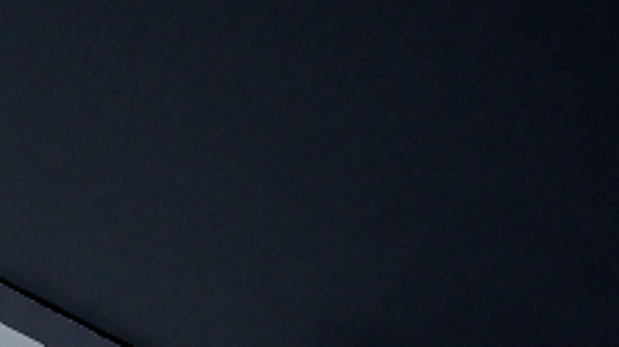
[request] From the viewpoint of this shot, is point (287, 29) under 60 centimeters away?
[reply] Nope.
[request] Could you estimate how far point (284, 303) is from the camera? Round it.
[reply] 97 centimeters.
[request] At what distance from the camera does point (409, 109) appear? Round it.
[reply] 89 centimeters.
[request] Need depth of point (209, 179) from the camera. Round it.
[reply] 95 centimeters.
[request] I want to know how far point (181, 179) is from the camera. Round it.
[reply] 96 centimeters.
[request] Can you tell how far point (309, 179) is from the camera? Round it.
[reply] 93 centimeters.
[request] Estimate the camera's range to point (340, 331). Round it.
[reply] 97 centimeters.
